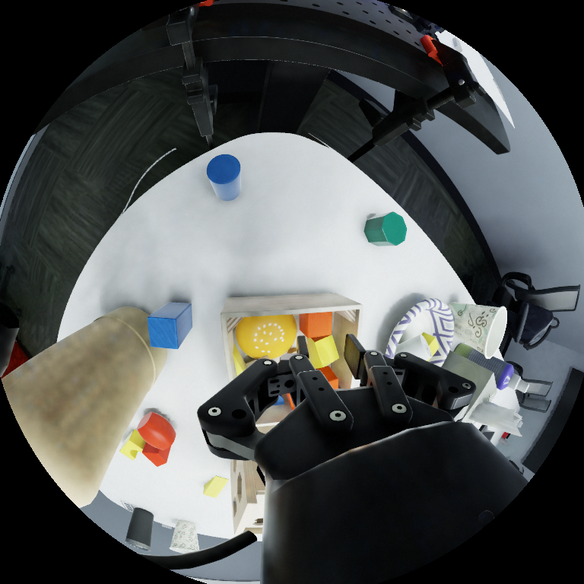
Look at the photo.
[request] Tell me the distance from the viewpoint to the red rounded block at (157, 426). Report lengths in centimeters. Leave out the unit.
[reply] 19.7
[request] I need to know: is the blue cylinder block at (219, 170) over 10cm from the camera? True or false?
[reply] True
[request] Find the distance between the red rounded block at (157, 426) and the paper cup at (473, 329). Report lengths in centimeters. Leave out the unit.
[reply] 47.7
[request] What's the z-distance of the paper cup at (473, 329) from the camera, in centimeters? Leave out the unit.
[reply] 23.5
